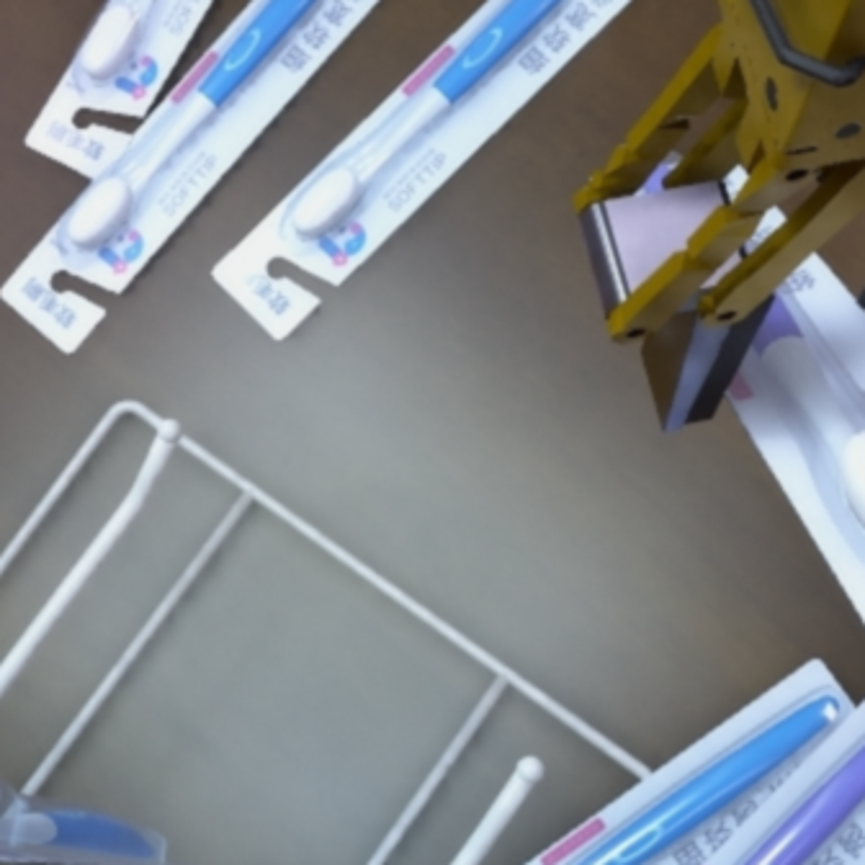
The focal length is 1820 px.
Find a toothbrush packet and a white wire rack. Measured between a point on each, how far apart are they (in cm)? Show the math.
Toothbrush packet: pixel (384, 189), depth ≈ 70.7 cm
White wire rack: pixel (65, 595), depth ≈ 39.6 cm
Offset across the image ≈ 15.7 cm
Depth offset = 70.7 - 39.6 = 31.1 cm
Total distance = sqrt(offset across the image^2 + depth offset^2) = sqrt(15.7^2 + 31.1^2) = 34.8 cm
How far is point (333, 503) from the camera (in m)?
0.688
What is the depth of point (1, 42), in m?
0.746
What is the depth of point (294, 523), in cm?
68.4
